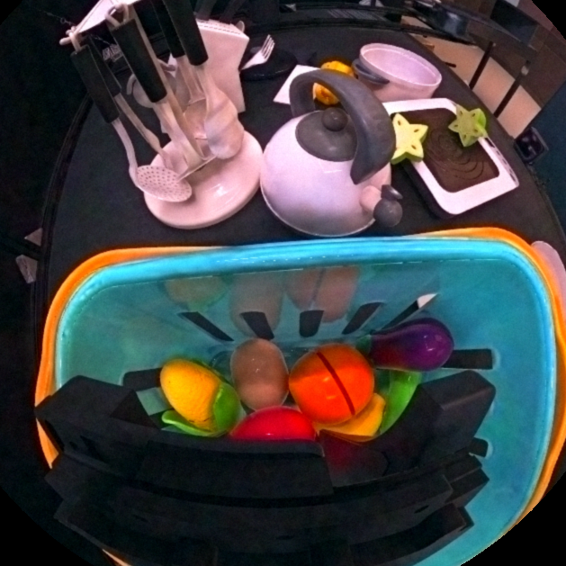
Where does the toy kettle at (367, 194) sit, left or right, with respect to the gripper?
Right
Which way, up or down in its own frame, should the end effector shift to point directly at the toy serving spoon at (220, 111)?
Up
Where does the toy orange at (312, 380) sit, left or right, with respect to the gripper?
Right
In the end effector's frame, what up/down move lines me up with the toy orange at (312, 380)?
Up 3.6 cm
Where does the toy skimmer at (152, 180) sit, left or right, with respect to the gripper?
Left
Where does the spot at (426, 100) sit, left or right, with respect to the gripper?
Right
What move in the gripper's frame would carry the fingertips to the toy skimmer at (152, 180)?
Left 11.0 cm, up 16.8 cm, forward 10.6 cm
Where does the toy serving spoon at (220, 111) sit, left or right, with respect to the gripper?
Left
